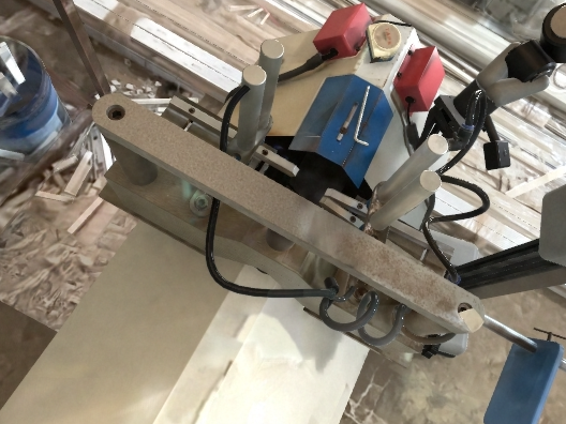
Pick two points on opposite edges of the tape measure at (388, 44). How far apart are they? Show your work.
Real span ≈ 7.2 cm
Edge pixels: (388, 20), (388, 61)
Apparent span = 61 - 20 = 41 px
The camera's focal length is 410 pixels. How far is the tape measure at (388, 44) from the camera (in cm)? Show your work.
Distance = focal length * real span / apparent span = 410 * 7.2 / 41 = 72.0 cm
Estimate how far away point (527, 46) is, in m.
0.578
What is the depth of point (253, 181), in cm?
42.8
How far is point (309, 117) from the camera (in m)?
0.756
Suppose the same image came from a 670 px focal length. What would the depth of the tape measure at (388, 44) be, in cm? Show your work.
Distance = focal length * real span / apparent span = 670 * 7.2 / 41 = 117.7 cm
